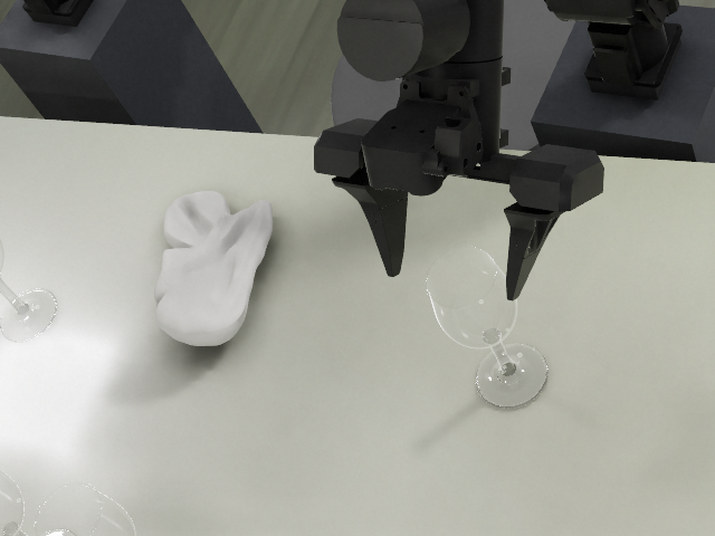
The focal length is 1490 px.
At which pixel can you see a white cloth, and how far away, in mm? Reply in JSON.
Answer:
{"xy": [219, 287], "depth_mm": 1212}

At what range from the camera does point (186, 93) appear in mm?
1627

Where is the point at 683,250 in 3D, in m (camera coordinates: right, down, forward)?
(0.245, -0.013, 1.126)

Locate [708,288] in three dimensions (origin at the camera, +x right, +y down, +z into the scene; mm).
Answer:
(259, 15, 1100)

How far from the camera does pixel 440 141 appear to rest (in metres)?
0.889

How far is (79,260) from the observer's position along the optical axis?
1332mm

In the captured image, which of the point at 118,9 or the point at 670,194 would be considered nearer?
the point at 670,194

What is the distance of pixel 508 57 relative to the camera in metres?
1.664

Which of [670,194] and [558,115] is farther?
[558,115]

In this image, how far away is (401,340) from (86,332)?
291mm

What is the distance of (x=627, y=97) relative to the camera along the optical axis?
1.228 meters

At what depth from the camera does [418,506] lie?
1.081m

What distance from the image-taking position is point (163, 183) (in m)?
1.350

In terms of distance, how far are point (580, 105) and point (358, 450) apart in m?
0.349

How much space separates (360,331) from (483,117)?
11.64 inches

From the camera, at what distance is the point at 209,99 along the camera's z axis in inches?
65.59

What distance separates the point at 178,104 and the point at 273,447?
22.76 inches

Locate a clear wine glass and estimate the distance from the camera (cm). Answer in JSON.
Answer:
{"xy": [474, 314], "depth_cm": 100.0}
